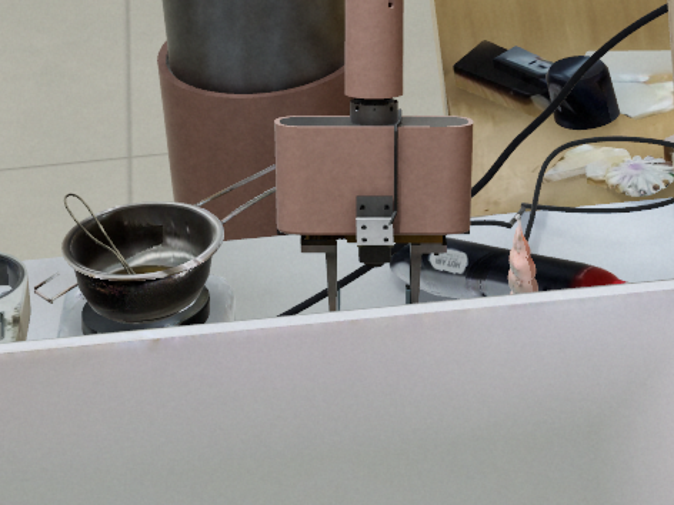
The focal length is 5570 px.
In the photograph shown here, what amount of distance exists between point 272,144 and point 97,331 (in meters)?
0.44

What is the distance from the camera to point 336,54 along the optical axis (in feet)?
15.28

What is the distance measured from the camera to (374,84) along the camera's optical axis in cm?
412.7

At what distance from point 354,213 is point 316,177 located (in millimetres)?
40

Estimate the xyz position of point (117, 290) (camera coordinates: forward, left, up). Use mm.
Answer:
(4227, 166, -29)

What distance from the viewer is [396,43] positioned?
412.8 cm

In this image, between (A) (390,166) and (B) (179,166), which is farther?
(B) (179,166)

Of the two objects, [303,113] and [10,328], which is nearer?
[10,328]

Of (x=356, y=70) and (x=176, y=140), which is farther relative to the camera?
(x=176, y=140)

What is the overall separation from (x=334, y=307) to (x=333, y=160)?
115 mm

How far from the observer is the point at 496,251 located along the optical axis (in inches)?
172.02

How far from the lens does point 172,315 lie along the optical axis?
13.970ft

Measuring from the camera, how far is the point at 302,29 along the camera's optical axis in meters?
4.62

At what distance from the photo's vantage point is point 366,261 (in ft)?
13.53

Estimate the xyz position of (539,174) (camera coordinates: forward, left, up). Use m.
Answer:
(4.531, -0.164, 0.063)

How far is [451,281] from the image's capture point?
172.54 inches

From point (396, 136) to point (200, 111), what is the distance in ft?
1.80
